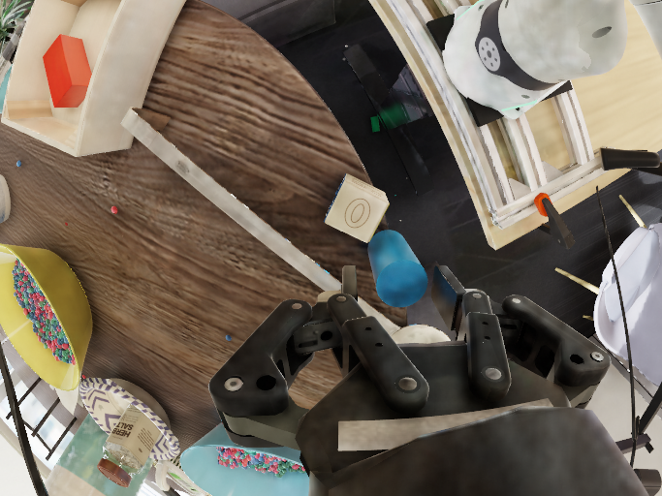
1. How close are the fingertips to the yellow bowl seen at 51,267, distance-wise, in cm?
Around 30.6 centimeters.
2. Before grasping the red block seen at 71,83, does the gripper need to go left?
Yes.
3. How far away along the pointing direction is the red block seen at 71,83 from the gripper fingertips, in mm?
Around 12 millimeters.
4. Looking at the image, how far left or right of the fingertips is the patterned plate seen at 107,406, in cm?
Left: 35.4 centimeters.
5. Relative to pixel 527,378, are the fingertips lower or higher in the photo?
Higher.
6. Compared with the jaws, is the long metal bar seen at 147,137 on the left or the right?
Left.
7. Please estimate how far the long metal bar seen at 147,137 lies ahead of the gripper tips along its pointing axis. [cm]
Around 0.8 centimeters.
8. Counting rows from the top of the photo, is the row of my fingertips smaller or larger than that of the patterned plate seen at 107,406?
Smaller.
